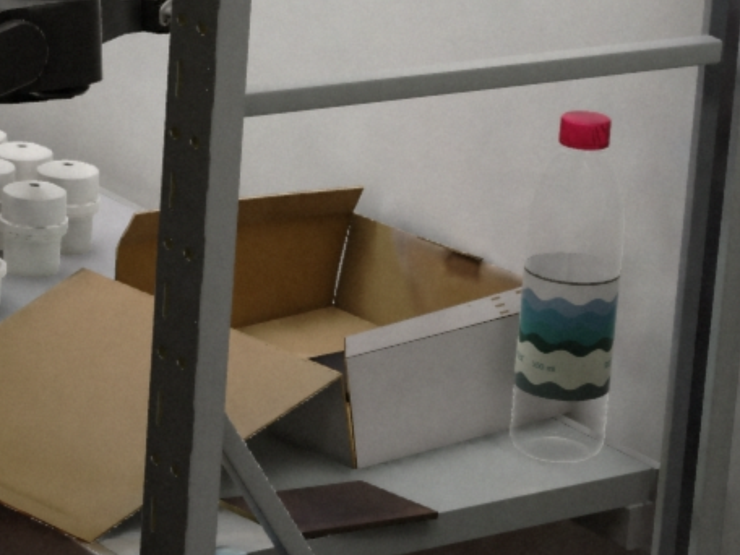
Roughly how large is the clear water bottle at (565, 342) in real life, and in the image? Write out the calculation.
True size ≈ 20.4 cm
Edges: (554, 462), (583, 151)
Size in pixels = sqrt((583 - 554)^2 + (462 - 151)^2) = 312 px
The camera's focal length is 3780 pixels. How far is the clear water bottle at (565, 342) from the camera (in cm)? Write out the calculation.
Depth = focal length * true size / size in pixels = 3780 * 20.4 / 312 = 247.2 cm
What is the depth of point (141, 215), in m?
2.55
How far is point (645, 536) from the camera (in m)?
2.46
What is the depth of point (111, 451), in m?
2.34
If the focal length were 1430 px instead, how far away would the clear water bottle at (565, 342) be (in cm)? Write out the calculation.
Depth = focal length * true size / size in pixels = 1430 * 20.4 / 312 = 93.5 cm
